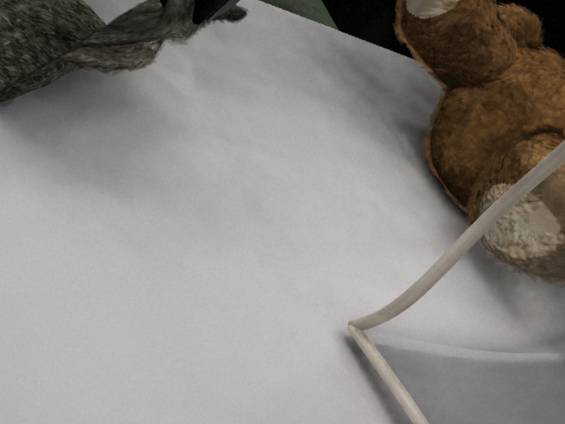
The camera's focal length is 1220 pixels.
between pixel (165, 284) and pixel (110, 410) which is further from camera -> Pixel (165, 284) is deeper.
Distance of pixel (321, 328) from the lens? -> Estimated at 60.4 cm.
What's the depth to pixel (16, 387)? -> Estimated at 42.7 cm.
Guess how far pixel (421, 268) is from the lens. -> 73.3 cm, roughly.
